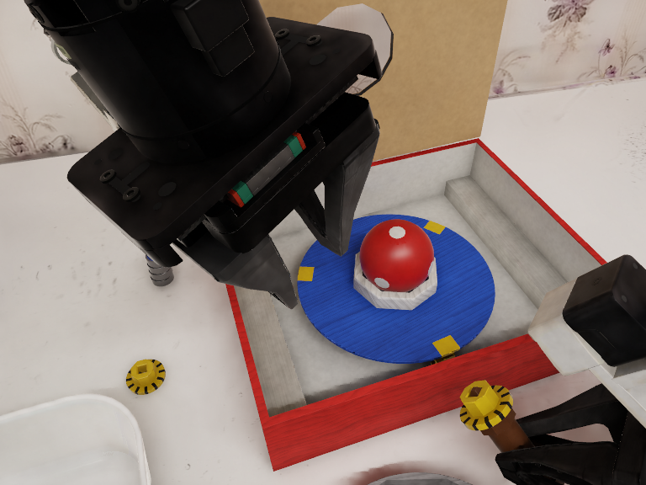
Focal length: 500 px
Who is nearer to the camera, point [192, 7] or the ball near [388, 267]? point [192, 7]
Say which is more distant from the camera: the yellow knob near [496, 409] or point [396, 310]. point [396, 310]
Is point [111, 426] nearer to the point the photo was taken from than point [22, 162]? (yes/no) yes
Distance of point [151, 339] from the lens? 455 mm
